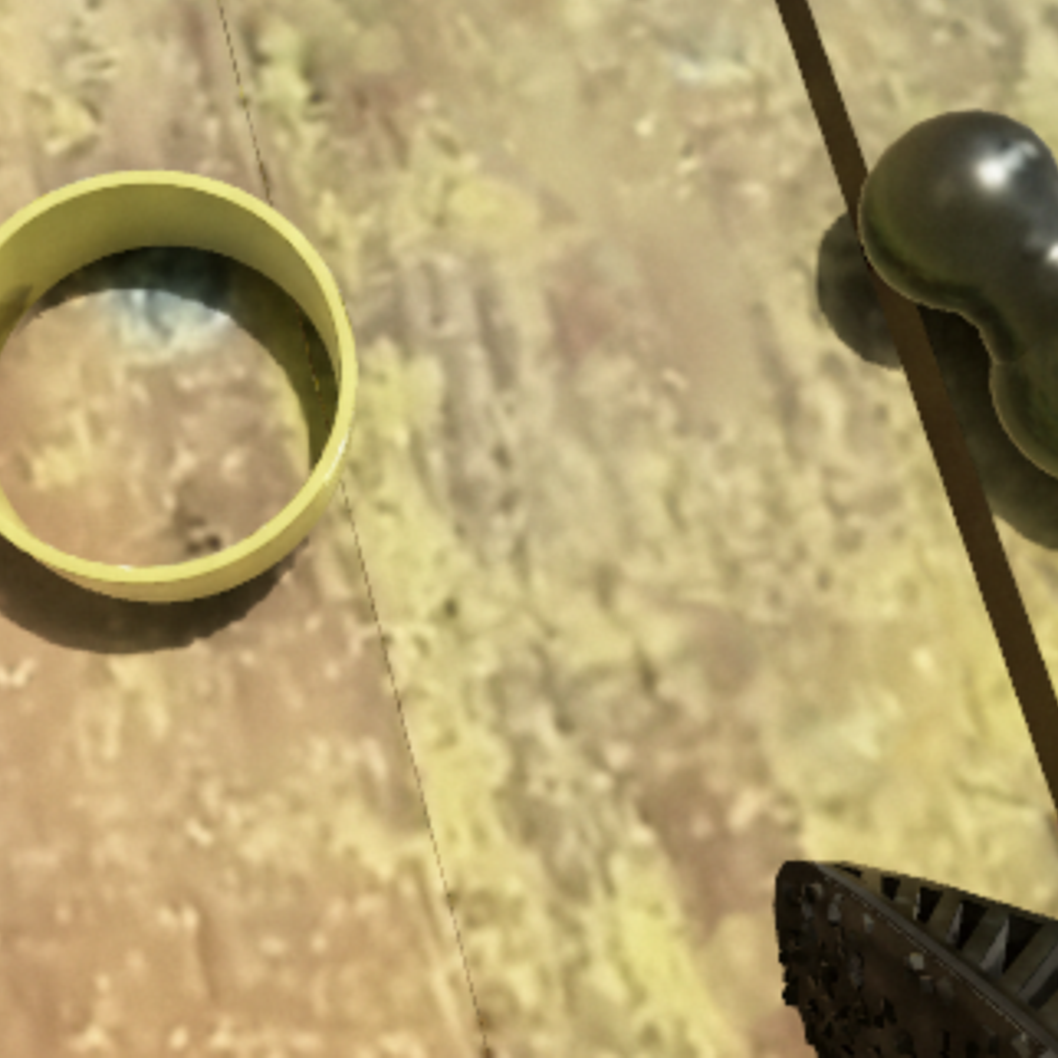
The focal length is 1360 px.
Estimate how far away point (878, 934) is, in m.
0.089
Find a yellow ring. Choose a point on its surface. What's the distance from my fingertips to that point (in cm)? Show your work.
Where the fingertips would meet: at (347, 863), depth ≈ 11.6 cm
Yellow ring: at (18, 284), depth ≈ 17.8 cm
Ahead = object depth - fingertip depth = 17.8 - 11.6 = 6.2 cm
Right of the fingertips ≈ -4.2 cm
Down from the fingertips ≈ -5.8 cm
Straight-line distance = √(ahead² + right² + down²) = √(6.2² + (-4.2)² + (-5.8)²) = 9.5 cm
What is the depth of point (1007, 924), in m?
0.088
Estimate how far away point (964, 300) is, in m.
0.171
